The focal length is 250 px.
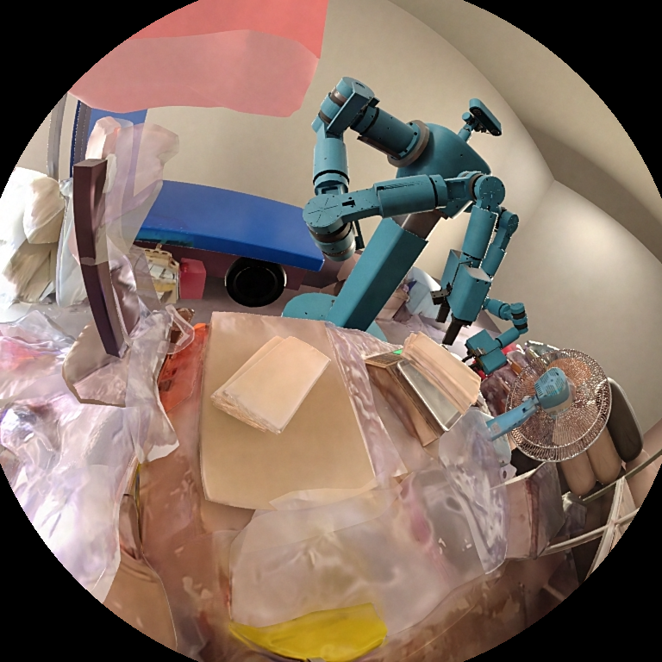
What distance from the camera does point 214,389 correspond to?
43.9 cm

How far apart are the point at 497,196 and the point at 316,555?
68.4cm

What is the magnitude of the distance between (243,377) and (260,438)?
4.98 inches

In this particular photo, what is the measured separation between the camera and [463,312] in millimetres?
384

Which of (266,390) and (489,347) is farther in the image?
(489,347)

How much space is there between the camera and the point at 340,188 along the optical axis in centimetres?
44.9

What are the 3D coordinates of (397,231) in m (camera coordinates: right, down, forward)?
(0.216, -0.322, 0.729)

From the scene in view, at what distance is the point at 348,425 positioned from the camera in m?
0.538

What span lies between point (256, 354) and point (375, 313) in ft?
2.008

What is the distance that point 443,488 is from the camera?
50.6cm

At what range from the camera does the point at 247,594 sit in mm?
213

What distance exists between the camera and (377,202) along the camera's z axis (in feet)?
1.195

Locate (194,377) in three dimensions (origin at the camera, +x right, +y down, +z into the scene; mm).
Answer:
(-278, 94, 440)

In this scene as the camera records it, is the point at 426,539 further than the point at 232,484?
Yes

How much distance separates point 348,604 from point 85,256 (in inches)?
25.06

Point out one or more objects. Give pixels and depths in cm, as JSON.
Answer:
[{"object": "blue electric fan", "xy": [558, 382], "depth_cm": 48.2}, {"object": "plastic sheet", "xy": [369, 605], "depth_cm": 24.5}]

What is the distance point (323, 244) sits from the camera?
1.434 ft

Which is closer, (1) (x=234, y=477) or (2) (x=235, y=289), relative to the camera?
(1) (x=234, y=477)
